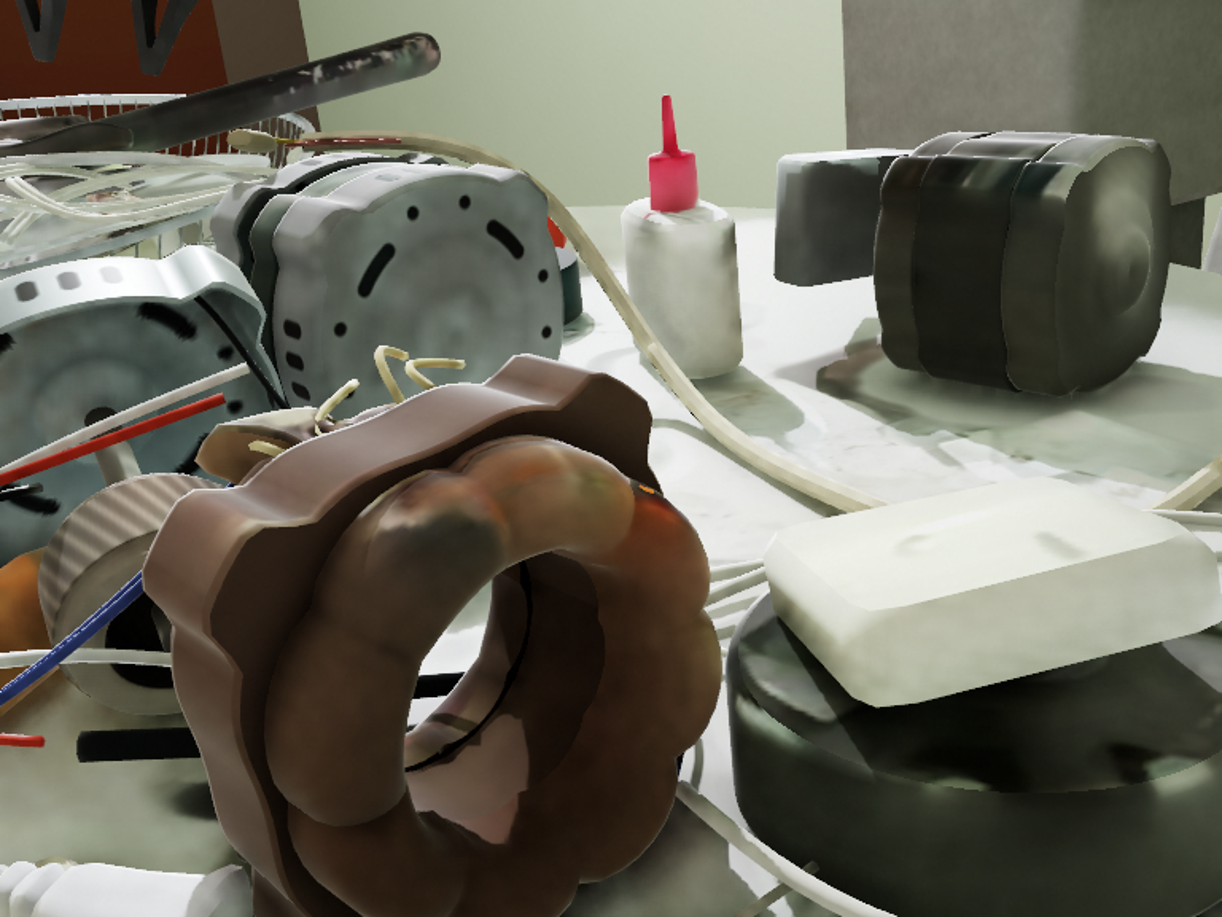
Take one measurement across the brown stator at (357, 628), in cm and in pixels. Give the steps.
Actual size ~ 9.2 cm
Opposite edges: (122, 588), (719, 692)
Size in pixels = sqrt((719 - 122)**2 + (692 - 588)**2) = 606 px
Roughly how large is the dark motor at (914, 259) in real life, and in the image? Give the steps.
Actual size ~ 12.1 cm
Opposite edges: (774, 255), (1169, 268)
Size in pixels = sqrt((1169 - 774)**2 + (268 - 255)**2) = 395 px
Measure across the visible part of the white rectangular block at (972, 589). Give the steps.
Actual size ~ 6.3 cm
Opposite edges: (789, 627), (1204, 542)
Size in pixels = sqrt((1204 - 789)**2 + (627 - 542)**2) = 424 px
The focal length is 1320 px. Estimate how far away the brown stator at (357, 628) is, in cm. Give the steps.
Distance from the camera = focal length * actual size / size in pixels = 1320 * 9.2 / 606 = 20.0 cm
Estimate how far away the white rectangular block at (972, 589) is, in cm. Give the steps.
Distance from the camera = focal length * actual size / size in pixels = 1320 * 6.3 / 424 = 19.6 cm
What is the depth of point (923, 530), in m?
0.216
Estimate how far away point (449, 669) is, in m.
0.278
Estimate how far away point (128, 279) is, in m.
0.292
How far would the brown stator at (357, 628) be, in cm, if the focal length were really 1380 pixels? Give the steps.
Distance from the camera = focal length * actual size / size in pixels = 1380 * 9.2 / 606 = 21.0 cm
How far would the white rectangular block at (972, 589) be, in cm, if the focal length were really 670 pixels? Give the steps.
Distance from the camera = focal length * actual size / size in pixels = 670 * 6.3 / 424 = 10.0 cm
